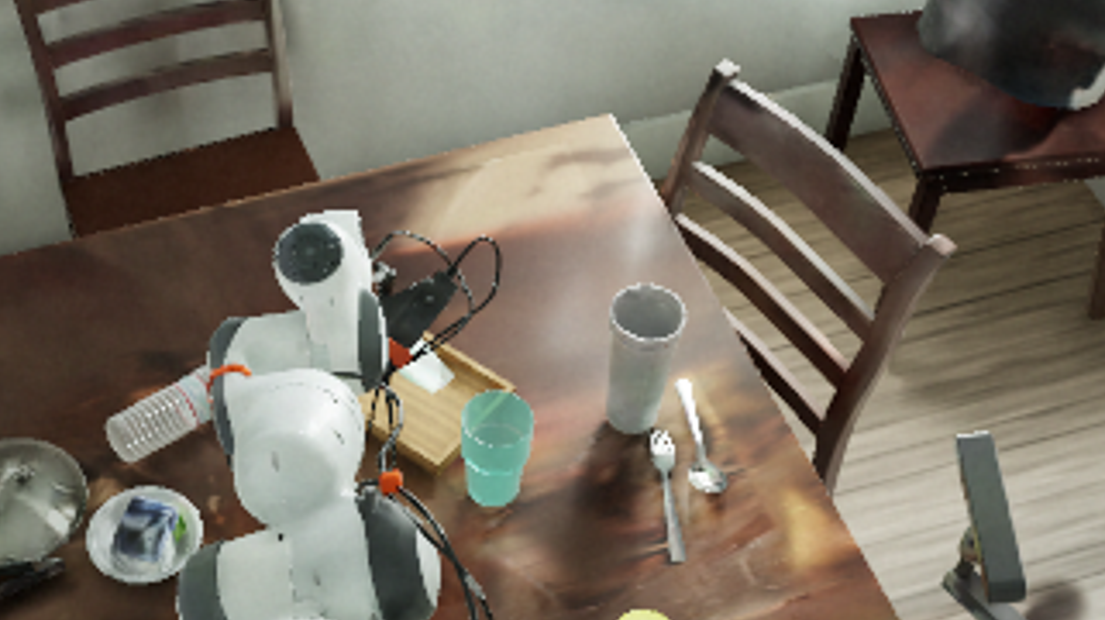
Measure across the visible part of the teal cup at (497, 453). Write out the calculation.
True size: about 14.7 cm
Edge pixels: (497, 390), (497, 506)
Apparent size = 506 - 390 = 116 px
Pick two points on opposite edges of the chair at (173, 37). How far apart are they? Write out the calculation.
True size: about 40.3 cm
Edge pixels: (34, 67), (282, 15)
Apparent size = sqrt((282 - 34)^2 + (67 - 15)^2) = 253 px
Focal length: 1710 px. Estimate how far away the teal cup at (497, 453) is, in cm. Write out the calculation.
Distance = focal length * true size / apparent size = 1710 * 14.7 / 116 = 216.7 cm
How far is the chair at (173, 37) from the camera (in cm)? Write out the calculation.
Distance = focal length * true size / apparent size = 1710 * 40.3 / 253 = 272.4 cm
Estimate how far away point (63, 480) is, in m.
2.131
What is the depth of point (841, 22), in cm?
335.8
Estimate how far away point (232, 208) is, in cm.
242.7
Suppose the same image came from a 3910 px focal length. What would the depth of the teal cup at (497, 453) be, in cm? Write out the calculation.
Distance = focal length * true size / apparent size = 3910 * 14.7 / 116 = 495.5 cm
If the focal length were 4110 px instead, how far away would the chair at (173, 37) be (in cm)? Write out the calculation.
Distance = focal length * true size / apparent size = 4110 * 40.3 / 253 = 654.7 cm
